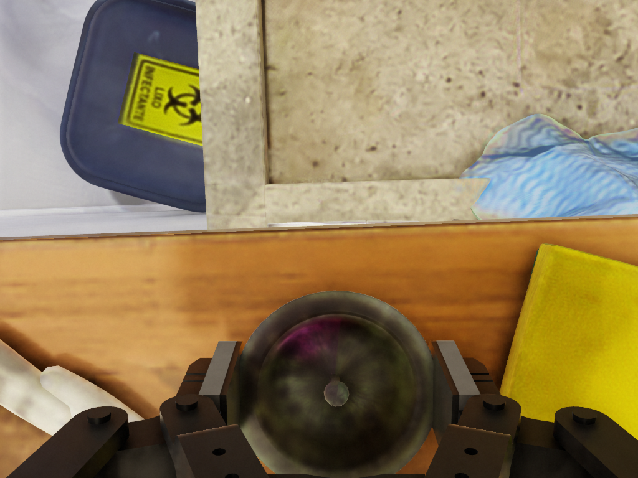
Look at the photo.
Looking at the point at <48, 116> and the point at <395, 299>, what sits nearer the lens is the point at <395, 299>.
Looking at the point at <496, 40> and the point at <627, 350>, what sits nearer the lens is the point at <627, 350>.
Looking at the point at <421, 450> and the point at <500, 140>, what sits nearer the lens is the point at <421, 450>.
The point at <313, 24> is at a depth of 456 millimeters.
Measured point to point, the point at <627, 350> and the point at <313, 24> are 313 millimeters apart.
